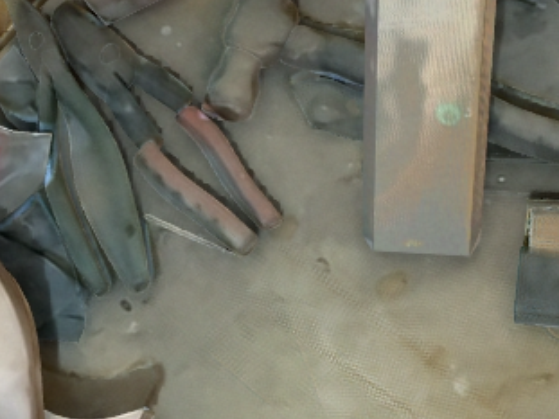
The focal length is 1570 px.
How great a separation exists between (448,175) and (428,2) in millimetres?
111

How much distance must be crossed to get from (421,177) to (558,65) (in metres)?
0.139

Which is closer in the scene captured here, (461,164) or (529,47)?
(461,164)

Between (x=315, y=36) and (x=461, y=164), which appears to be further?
(x=315, y=36)

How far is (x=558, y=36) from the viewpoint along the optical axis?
1.007 meters

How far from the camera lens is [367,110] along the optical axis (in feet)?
3.007

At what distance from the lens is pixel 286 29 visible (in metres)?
1.003

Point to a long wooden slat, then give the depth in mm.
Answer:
[408,9], 865 mm

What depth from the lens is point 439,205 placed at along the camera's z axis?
0.932 m

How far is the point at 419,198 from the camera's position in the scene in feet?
3.055

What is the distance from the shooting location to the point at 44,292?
94.5 cm

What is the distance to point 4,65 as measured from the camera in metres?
1.010

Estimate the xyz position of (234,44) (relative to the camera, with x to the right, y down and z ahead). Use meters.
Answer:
(-0.029, -0.105, 1.001)

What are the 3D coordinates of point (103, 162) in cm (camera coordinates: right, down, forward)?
(-11.0, -2.9, 97.8)

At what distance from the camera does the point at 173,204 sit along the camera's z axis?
0.974 meters

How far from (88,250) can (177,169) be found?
0.075 metres

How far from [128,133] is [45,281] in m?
0.113

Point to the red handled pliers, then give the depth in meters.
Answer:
[87,36], 1.012 meters
